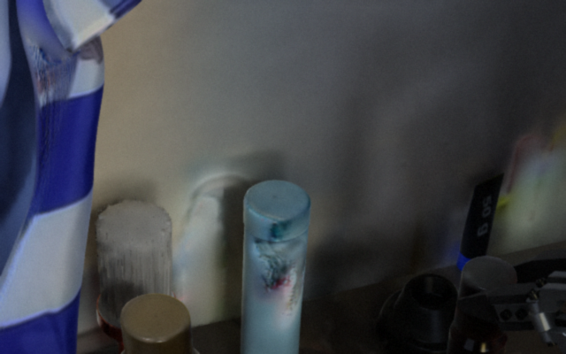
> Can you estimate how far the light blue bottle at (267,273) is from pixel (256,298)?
The segment joining pixel (256,298) and the light blue bottle at (267,273) has a length of 24 millimeters.
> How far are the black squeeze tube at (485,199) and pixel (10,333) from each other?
Going straight from the black squeeze tube at (485,199) to pixel (10,333) covers 524 millimeters.
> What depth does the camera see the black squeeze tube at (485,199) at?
The estimated depth of the black squeeze tube at (485,199) from the camera is 913 millimeters.
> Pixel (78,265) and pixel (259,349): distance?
Measured in 3D, the distance from pixel (78,265) to pixel (259,349) is 353 millimeters.
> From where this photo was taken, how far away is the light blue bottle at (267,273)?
Seen from the camera, the light blue bottle at (267,273) lies at a depth of 765 millimeters.
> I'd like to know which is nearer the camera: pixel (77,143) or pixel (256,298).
Comparing pixel (77,143) and pixel (256,298), the smaller distance from the camera belongs to pixel (77,143).
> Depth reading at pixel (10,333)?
The estimated depth of pixel (10,333) from the camera is 464 millimeters.
